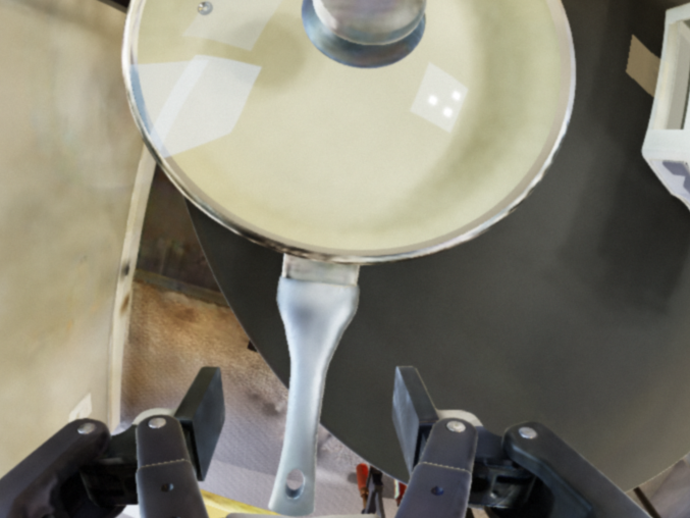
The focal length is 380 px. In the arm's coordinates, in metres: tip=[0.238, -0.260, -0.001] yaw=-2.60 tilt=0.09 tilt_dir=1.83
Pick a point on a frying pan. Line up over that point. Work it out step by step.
Frying pan: pixel (313, 332)
Spot straight below the gripper: (312, 302)
Gap right in the image ≈ 0.001 m
Gap up in the image ≈ -0.017 m
Image right, in the arm's axes = (cos(yaw), sin(yaw)) = (cos(-2.60), sin(-2.60)) = (-0.857, -0.516)
Image up, in the arm's axes = (-sin(yaw), cos(yaw)) = (0.516, -0.857)
Move = gap right × image right + gap up × image up = 0.001 × (-0.857, -0.516) + (-0.017) × (0.516, -0.857) = (-0.010, 0.014) m
Goal = tip + move = (0.238, -0.260) + (-0.010, 0.014) = (0.228, -0.246) m
Length of the move = √((-0.010)² + 0.014²) = 0.017 m
Already lined up (within 0.02 m)? 0.017 < 0.02, so yes
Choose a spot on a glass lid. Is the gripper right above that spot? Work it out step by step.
Glass lid: pixel (308, 84)
Spot straight below the gripper: (312, 302)
Gap right in the image ≈ -0.001 m
Gap up in the image ≈ 0.120 m
Image right, in the arm's axes = (cos(yaw), sin(yaw)) = (cos(-2.60), sin(-2.60)) = (-0.857, -0.516)
Image up, in the arm's axes = (-sin(yaw), cos(yaw)) = (0.516, -0.857)
Move = gap right × image right + gap up × image up = -0.001 × (-0.857, -0.516) + 0.120 × (0.516, -0.857) = (0.063, -0.102) m
Goal = tip + move = (0.238, -0.260) + (0.063, -0.102) = (0.301, -0.362) m
Length of the move = √(0.063² + (-0.102)²) = 0.120 m
Lined up (within 0.02 m)? 0.120 ≥ 0.02, so no
